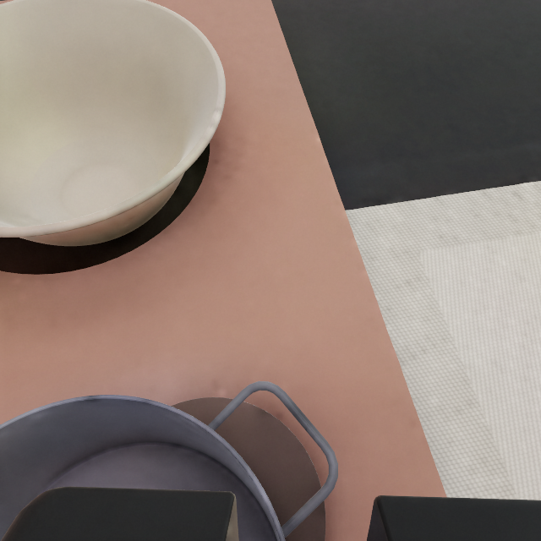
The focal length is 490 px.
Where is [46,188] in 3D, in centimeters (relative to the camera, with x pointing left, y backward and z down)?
(15.3, -33.3, -5.6)

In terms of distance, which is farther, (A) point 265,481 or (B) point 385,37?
(B) point 385,37

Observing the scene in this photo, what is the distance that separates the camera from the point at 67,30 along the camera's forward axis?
1.037 feet

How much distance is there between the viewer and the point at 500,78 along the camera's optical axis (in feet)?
1.328

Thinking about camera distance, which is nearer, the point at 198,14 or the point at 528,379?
the point at 528,379

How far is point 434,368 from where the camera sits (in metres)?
0.279

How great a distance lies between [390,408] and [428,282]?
106mm

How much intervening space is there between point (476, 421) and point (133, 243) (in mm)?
232

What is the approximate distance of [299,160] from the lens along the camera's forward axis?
0.995 feet

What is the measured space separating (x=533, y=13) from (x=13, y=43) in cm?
43.8

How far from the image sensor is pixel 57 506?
4.4cm

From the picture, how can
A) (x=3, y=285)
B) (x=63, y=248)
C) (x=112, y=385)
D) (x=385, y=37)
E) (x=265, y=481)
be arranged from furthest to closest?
(x=385, y=37), (x=63, y=248), (x=3, y=285), (x=112, y=385), (x=265, y=481)

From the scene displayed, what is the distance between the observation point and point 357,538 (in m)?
0.201

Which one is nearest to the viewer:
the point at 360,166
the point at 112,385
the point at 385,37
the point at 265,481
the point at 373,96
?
the point at 265,481

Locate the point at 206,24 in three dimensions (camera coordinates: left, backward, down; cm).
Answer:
(4.8, -37.0, -18.6)

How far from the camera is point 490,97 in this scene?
0.393m

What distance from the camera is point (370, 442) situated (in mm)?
220

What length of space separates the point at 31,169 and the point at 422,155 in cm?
27.7

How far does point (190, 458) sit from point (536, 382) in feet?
0.653

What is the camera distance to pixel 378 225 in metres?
0.328

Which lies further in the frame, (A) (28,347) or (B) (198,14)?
(B) (198,14)

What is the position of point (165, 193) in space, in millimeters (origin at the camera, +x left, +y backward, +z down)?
(58, -268, -42)

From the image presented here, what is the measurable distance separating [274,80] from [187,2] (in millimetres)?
113
